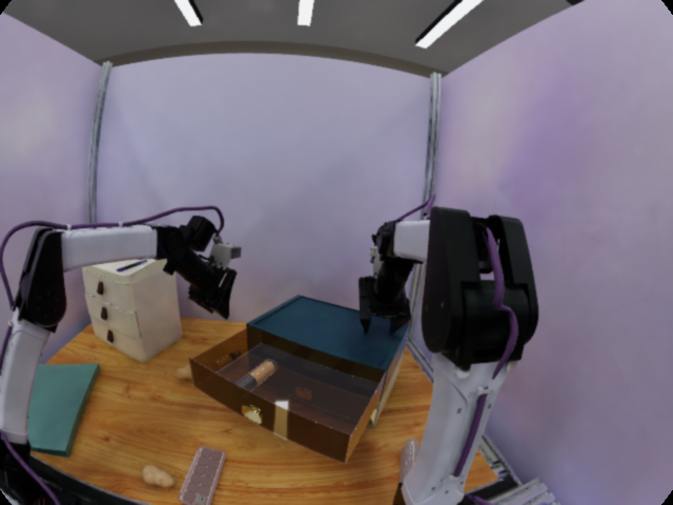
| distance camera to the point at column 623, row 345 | 25 cm |
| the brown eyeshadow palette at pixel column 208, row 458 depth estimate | 38 cm |
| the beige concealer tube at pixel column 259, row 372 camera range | 50 cm |
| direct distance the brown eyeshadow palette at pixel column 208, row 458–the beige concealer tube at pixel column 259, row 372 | 20 cm |
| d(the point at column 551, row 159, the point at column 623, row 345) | 36 cm |
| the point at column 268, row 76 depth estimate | 77 cm |
